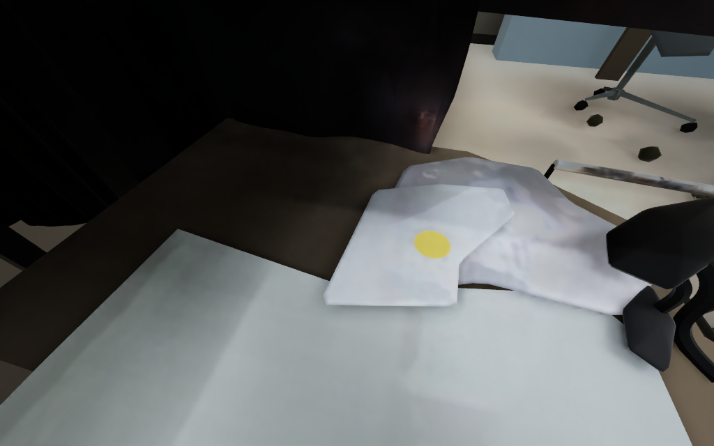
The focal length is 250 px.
(1) How far is the dark hexagonal slab @ (654, 329) located from the papers @ (393, 230)? Use inches.
Solution: 5.4 inches
(2) Let me know the depth of point (295, 104). Use inches.
Solution: 10.0 inches
(3) Could you check if the dark hexagonal slab @ (654, 329) is closer to the camera than 11 inches? True or false?
Solution: true
